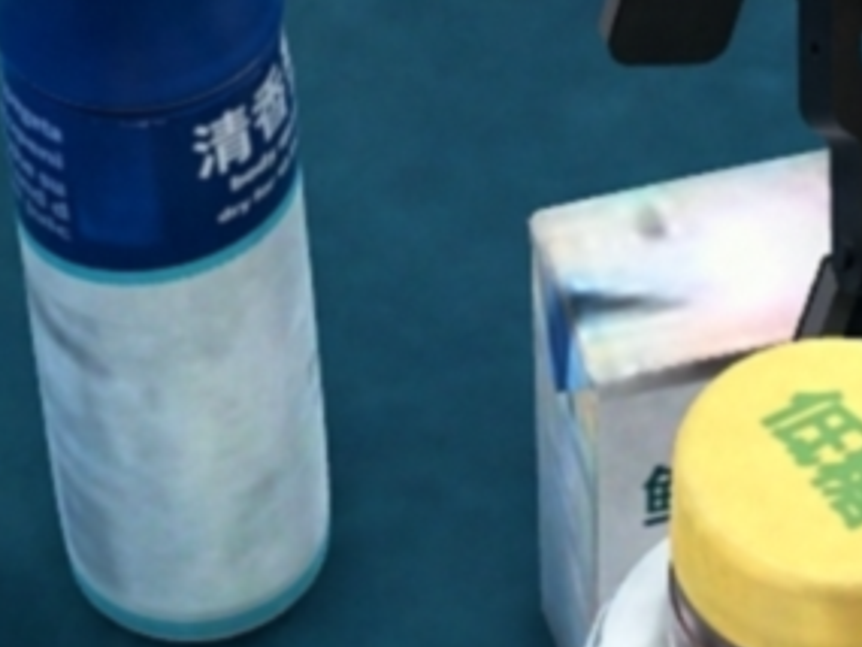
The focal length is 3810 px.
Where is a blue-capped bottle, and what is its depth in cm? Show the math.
Location: (155, 473)
Endpoints: (36, 355), (314, 325)
Apparent size = √((314 - 36)² + (355 - 325)²) = 280 px
Actual size ≈ 4.8 cm
Depth = focal length × actual size / apparent size = 3810 × 4.8 / 280 = 65.3 cm
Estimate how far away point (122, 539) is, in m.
0.681
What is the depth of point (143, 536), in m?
0.678
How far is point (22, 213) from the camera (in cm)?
63.5
